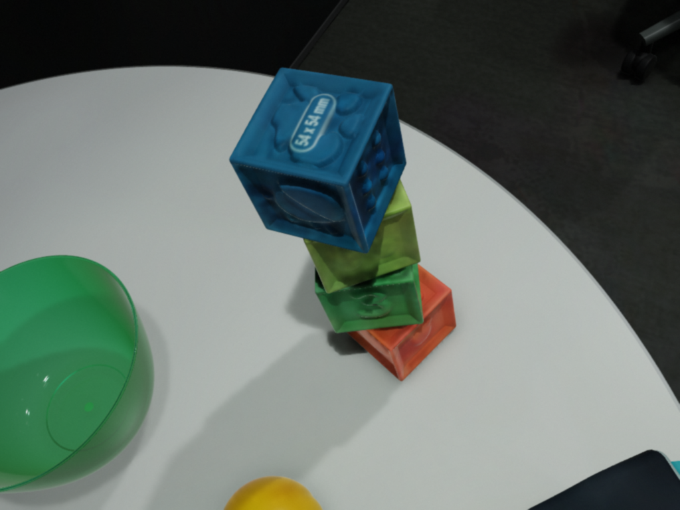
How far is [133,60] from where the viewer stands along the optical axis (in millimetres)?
1222

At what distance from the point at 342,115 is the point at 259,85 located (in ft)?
1.160

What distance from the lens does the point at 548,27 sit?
1.585 meters

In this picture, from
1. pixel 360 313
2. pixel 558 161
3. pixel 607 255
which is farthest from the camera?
pixel 558 161

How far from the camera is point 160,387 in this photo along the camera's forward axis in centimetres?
47.2

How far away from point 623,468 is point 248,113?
449 mm

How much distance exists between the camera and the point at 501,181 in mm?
1388

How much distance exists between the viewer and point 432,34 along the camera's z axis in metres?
1.652

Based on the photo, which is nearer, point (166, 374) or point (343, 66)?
point (166, 374)

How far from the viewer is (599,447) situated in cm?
39.3

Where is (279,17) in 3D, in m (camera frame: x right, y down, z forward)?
(-0.141, -0.552, 1.549)

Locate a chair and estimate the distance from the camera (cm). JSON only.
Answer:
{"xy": [637, 62], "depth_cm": 141.5}

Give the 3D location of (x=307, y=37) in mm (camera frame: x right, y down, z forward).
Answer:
(-81, -547, 1678)

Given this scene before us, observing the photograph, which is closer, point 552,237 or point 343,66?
point 552,237

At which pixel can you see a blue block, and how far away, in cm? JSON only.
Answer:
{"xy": [335, 156], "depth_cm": 26.8}

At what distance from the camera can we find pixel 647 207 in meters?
1.290

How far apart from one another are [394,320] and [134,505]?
20.9cm

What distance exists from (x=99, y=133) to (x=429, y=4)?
1.294 meters

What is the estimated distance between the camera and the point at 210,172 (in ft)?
1.863
